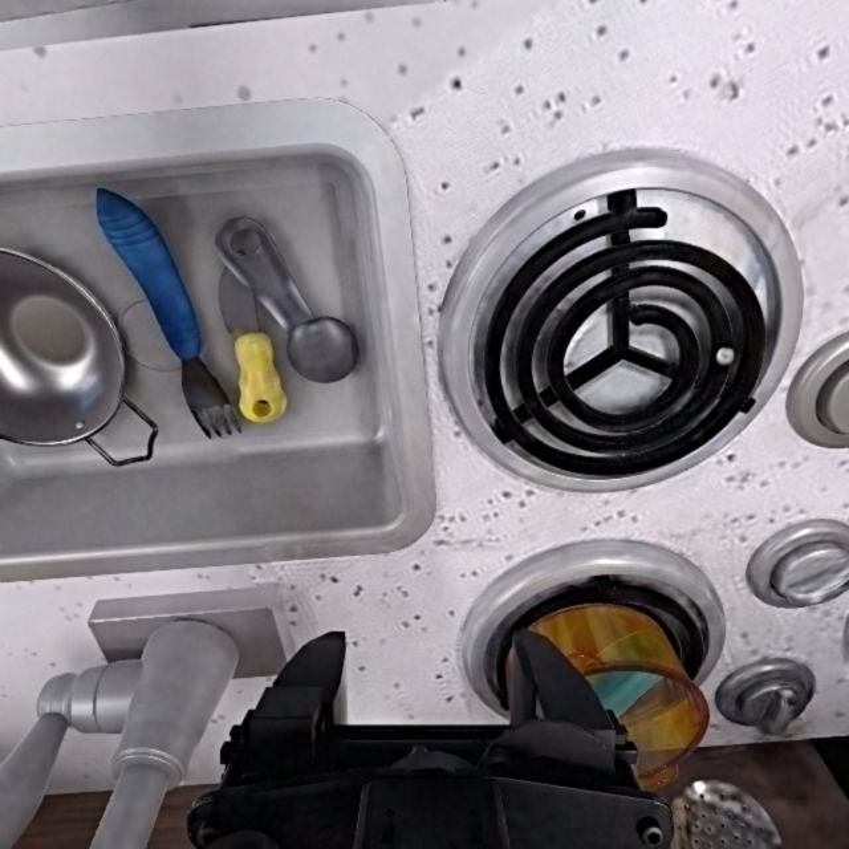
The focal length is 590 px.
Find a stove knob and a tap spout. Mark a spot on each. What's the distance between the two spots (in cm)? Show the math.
Stove knob: pixel (771, 697), depth: about 32.1 cm
Tap spout: pixel (122, 821), depth: about 21.4 cm
Gap across the image: about 29.6 cm
Depth gap = 32.1 - 21.4 = 10.7 cm
Straight-line distance = sqrt(gap across the image^2 + depth gap^2) = sqrt(29.6^2 + 10.7^2) = 31.5 cm
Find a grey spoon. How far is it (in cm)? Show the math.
Pixel: (261, 272)
Opposite edges: (219, 228), (346, 376)
Size in pixels = sqrt((346 - 219)^2 + (376 - 228)^2) = 195 px
True size: about 8.9 cm
Distance from the camera = focal length * true size / size in pixels = 590 * 8.9 / 195 = 26.9 cm
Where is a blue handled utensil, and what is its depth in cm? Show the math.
Pixel: (174, 305)
Opposite edges: (111, 191), (230, 433)
Size in pixels = sqrt((230 - 111)^2 + (433 - 191)^2) = 270 px
True size: about 12.8 cm
Distance from the camera = focal length * true size / size in pixels = 590 * 12.8 / 270 = 28.0 cm
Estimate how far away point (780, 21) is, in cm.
18.1
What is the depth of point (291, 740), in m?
0.137
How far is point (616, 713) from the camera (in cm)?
26.9
